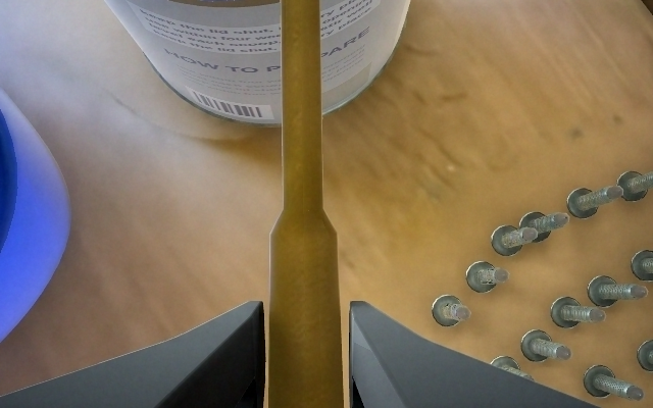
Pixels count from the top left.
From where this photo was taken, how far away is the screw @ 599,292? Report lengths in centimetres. 29.0 cm.
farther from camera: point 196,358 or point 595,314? Point 595,314.
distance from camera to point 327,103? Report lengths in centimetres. 29.2 cm.
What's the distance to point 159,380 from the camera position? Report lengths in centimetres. 6.0 cm.
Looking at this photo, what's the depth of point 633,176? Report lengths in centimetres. 29.9 cm.
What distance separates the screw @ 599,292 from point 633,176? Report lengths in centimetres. 5.4 cm.
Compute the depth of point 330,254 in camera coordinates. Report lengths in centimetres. 10.4 cm.
